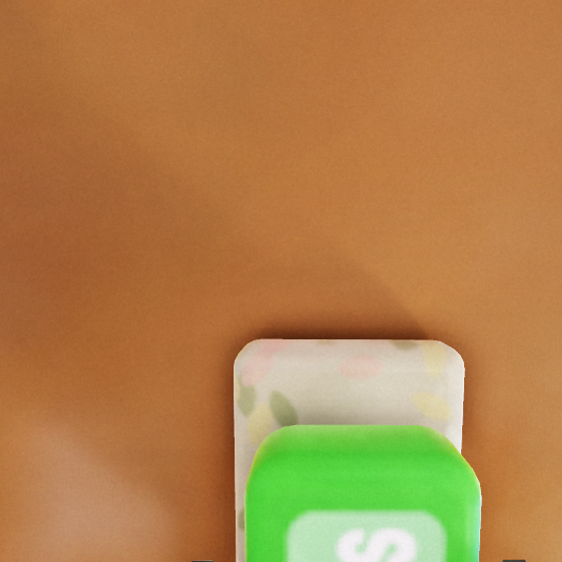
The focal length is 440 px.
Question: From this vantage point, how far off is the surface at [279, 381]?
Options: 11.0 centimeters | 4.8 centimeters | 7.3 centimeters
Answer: 11.0 centimeters

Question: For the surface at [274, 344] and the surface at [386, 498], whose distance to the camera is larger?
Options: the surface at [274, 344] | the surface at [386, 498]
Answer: the surface at [274, 344]

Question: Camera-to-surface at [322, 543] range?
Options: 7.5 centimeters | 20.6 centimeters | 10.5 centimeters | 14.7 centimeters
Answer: 7.5 centimeters

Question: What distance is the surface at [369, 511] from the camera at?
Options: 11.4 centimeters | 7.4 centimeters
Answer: 7.4 centimeters

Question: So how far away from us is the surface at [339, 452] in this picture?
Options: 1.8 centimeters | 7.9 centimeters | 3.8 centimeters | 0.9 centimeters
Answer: 7.9 centimeters

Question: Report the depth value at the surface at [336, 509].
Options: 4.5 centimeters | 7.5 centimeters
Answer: 7.5 centimeters

